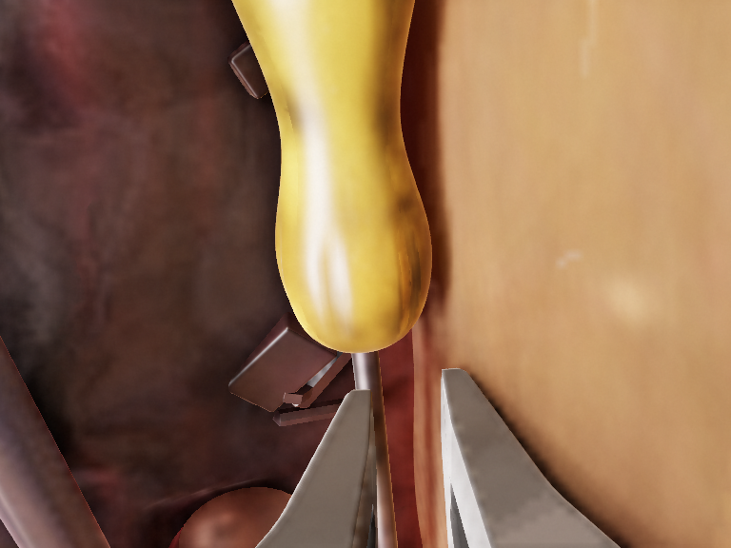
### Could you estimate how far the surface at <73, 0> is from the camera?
about 8.2 centimeters

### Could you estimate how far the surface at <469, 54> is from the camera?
about 8.7 centimeters

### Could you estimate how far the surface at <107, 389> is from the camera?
about 10.6 centimeters

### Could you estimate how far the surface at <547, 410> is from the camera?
about 8.6 centimeters

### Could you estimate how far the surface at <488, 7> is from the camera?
about 8.0 centimeters

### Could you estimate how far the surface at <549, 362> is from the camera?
about 8.3 centimeters

